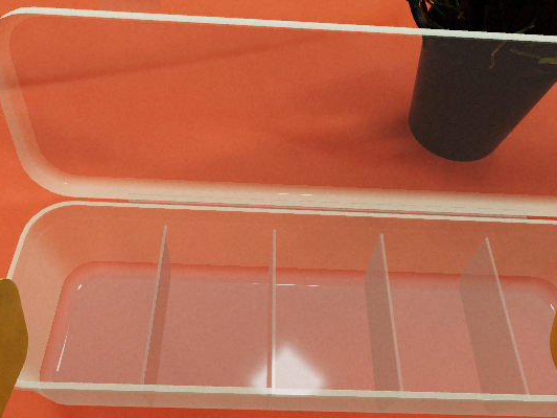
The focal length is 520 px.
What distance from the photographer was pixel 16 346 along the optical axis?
8.0 centimetres

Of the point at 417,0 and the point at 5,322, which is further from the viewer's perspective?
the point at 417,0

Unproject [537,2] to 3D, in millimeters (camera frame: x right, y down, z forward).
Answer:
(104, -83, 209)

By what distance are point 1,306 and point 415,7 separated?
0.27m

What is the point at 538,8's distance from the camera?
8.25 inches

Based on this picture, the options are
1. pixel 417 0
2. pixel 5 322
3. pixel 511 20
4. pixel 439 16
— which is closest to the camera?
pixel 5 322

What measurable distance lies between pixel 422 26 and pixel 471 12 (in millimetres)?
29

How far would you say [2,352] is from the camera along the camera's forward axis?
3.02 inches

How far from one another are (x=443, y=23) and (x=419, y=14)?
3.4 centimetres

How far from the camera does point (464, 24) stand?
259mm

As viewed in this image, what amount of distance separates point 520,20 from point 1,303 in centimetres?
21.7

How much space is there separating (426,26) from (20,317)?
0.27m

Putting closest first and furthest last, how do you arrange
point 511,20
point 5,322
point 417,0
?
point 5,322 < point 511,20 < point 417,0

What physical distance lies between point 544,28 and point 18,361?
23.7cm

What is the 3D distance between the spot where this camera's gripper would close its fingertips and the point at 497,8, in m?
0.21

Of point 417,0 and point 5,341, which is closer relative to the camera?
point 5,341

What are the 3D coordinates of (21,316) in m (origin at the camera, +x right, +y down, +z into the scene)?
(-0.041, 0.017, 0.082)

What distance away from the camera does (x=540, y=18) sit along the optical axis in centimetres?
20.8

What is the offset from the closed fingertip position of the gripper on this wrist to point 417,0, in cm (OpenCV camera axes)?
(7.4, -12.9, 19.9)

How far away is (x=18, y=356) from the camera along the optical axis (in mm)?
81

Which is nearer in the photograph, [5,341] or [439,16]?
[5,341]

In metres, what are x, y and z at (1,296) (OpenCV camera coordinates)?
(-0.041, 0.013, 0.076)

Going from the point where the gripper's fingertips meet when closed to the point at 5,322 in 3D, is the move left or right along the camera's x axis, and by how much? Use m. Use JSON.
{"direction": "left", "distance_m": 0.042}

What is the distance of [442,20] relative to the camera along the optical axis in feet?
1.03

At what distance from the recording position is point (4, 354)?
0.08m

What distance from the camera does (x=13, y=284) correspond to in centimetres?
7.9
